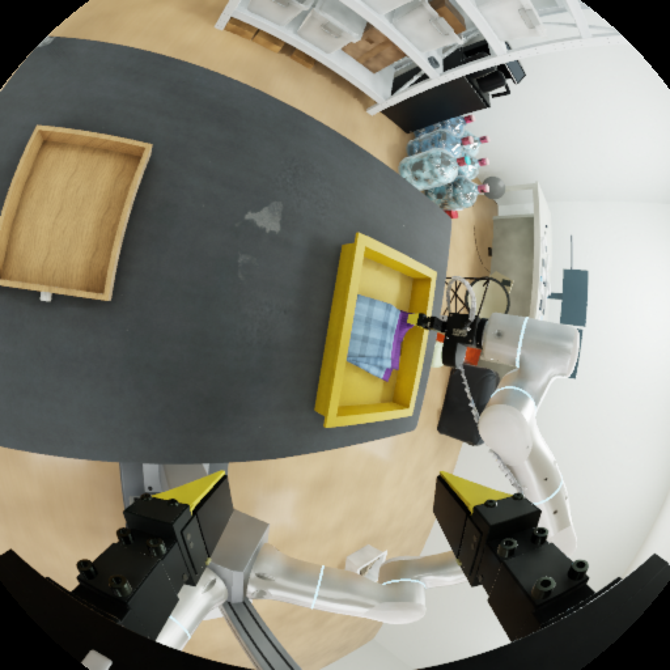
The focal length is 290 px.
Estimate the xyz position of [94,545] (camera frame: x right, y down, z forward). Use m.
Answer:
(-1.206, 1.055, 0.787)

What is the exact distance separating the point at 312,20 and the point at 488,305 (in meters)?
1.90

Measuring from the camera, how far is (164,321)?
0.39 m

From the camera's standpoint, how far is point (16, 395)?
22.9 cm

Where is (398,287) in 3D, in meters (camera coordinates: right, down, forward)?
(0.159, -0.120, 0.701)

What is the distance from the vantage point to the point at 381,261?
62.5 cm

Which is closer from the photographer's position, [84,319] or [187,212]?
[84,319]

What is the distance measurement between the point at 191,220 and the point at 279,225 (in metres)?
0.16

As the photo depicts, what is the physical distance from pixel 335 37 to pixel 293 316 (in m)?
1.55

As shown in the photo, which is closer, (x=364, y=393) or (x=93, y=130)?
(x=93, y=130)

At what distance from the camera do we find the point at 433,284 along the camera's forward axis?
2.291ft

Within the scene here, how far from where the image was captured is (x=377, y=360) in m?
0.64

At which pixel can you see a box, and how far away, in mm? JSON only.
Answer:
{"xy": [63, 237], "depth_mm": 261}

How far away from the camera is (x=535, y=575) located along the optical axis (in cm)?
4.0

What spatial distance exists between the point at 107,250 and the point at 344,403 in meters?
0.55

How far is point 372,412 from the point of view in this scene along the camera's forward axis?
0.61 metres

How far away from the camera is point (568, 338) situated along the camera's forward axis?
0.39 m

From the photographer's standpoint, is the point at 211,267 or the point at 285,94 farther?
the point at 285,94
